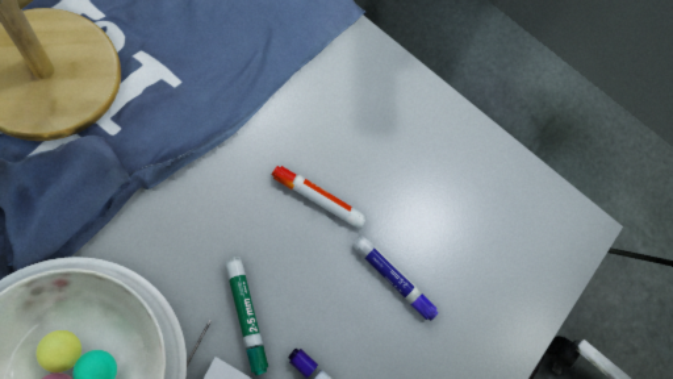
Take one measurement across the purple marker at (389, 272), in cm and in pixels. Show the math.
Real size: about 9.4 cm
Endpoints: (356, 239), (416, 299)
Apparent size = sqrt((416 - 356)^2 + (299 - 239)^2) = 85 px
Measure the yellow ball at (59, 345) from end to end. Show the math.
Real size: about 3.8 cm
Endpoints: (59, 330), (59, 372)
Apparent size = 372 - 330 = 42 px
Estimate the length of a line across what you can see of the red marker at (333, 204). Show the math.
Real size: about 9.5 cm
Endpoints: (293, 180), (364, 223)
Apparent size = sqrt((364 - 293)^2 + (223 - 180)^2) = 83 px
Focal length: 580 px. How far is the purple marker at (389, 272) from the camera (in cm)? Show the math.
Depth = focal length * real size / apparent size = 580 * 9.4 / 85 = 64.1 cm
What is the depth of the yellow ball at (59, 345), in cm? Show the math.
Depth = focal length * real size / apparent size = 580 * 3.8 / 42 = 52.5 cm
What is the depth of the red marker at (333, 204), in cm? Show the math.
Depth = focal length * real size / apparent size = 580 * 9.5 / 83 = 66.4 cm
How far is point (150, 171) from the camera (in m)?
0.642
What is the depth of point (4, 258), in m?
0.593
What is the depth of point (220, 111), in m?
0.692
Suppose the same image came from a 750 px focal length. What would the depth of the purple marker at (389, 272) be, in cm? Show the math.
Depth = focal length * real size / apparent size = 750 * 9.4 / 85 = 82.9 cm
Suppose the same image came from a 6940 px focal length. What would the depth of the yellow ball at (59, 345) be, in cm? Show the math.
Depth = focal length * real size / apparent size = 6940 * 3.8 / 42 = 627.9 cm
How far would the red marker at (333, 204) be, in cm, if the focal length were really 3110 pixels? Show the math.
Depth = focal length * real size / apparent size = 3110 * 9.5 / 83 = 356.0 cm
